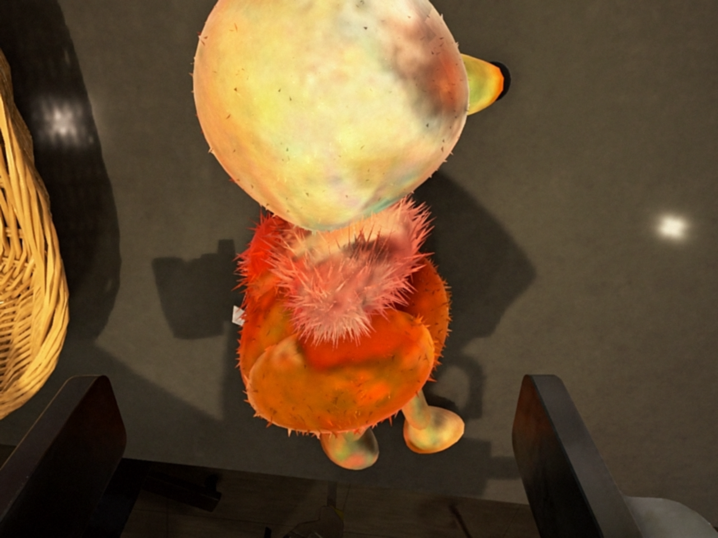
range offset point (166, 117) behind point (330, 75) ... 0.077 m
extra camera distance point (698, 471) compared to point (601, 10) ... 0.124 m
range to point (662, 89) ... 0.198 m
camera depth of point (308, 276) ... 0.158 m
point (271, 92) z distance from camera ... 0.128 m
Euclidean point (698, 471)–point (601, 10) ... 0.282 m
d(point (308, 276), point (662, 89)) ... 0.161 m
